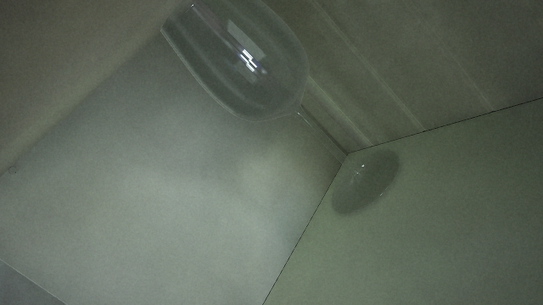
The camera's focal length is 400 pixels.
* **closest to lens, point (90, 299) or point (249, 202):** Point (90, 299)
* **farther from viewpoint point (156, 61) vs the wine glass located at (245, 83):** Point (156, 61)
* **camera range to point (262, 303):** 14.6 inches
* **point (137, 285) depth from viewpoint:** 12.5 inches
